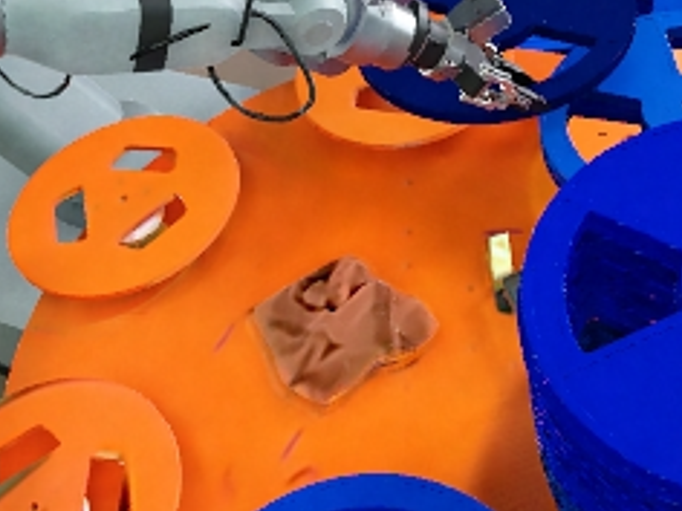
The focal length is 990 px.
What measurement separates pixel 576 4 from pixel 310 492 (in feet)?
2.027

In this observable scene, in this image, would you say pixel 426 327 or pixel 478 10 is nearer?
pixel 478 10

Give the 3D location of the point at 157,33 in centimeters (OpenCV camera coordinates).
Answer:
(-14.0, -17.2, 77.5)

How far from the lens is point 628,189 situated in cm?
74.0

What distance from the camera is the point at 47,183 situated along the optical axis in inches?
49.30

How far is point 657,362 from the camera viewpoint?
0.646 m

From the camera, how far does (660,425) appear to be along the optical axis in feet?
2.030

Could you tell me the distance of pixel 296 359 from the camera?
1.036m

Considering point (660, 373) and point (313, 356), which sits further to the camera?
point (313, 356)

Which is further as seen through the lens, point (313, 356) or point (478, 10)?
point (313, 356)

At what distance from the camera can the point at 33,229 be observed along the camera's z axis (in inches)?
47.54

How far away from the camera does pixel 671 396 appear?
0.629 m

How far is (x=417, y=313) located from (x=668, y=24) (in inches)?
18.17

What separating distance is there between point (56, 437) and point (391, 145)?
18.83 inches

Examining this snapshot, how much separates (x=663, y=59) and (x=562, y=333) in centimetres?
54.7

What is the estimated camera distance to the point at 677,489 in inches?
23.89

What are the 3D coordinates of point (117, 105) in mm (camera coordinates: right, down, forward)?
(-348, -237, 1594)
